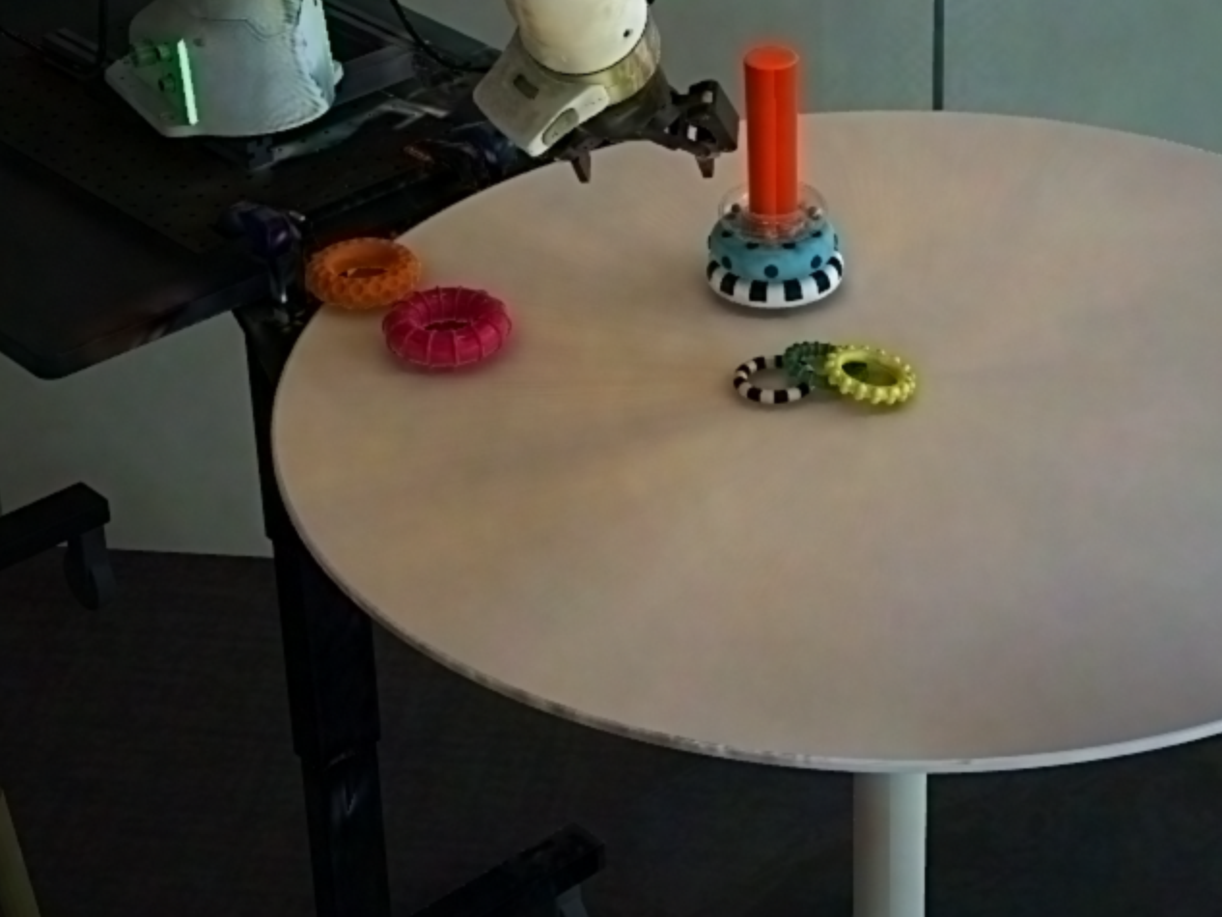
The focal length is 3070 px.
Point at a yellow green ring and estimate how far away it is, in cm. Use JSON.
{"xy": [877, 392], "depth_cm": 219.9}
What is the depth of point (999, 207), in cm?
248.6
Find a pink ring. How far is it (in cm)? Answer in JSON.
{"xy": [410, 334], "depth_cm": 227.6}
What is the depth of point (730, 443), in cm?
217.8
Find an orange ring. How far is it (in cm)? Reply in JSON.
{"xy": [325, 286], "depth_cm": 236.1}
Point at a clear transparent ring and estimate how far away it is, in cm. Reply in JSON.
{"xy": [740, 228], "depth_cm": 232.4}
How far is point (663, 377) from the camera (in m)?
2.26
